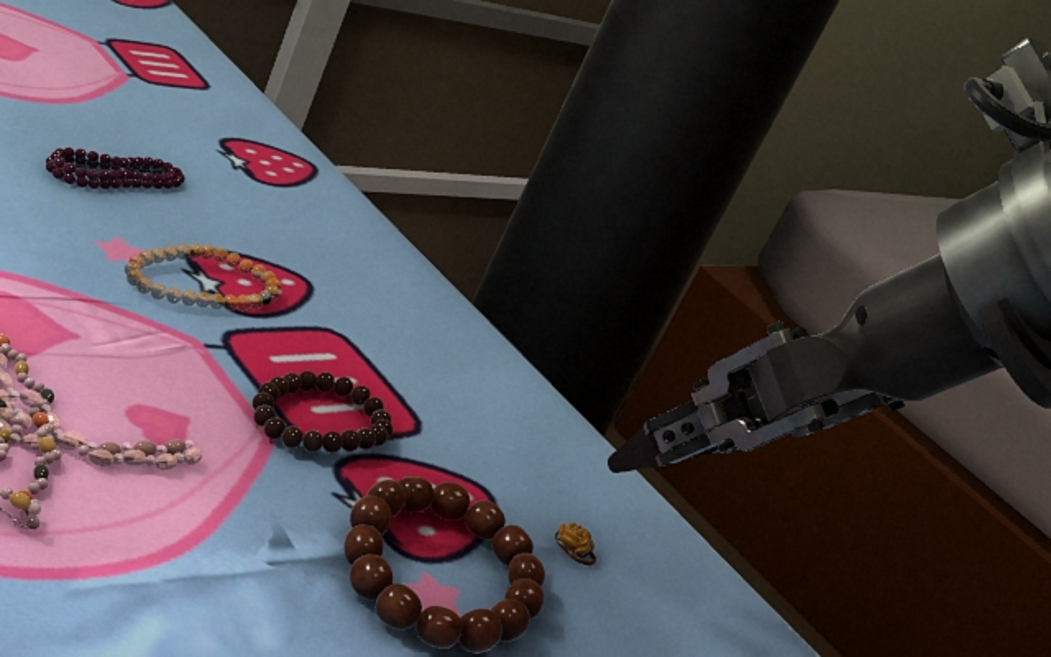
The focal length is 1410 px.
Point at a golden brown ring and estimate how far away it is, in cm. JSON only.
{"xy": [567, 536], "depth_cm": 66.0}
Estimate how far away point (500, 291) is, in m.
0.96
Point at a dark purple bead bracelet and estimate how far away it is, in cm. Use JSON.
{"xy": [56, 165], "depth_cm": 76.1}
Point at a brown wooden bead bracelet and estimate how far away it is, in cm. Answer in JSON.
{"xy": [504, 623], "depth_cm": 57.9}
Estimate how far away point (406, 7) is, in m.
1.58
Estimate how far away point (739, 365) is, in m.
0.56
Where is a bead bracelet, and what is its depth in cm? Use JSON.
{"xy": [265, 278], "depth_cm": 75.1}
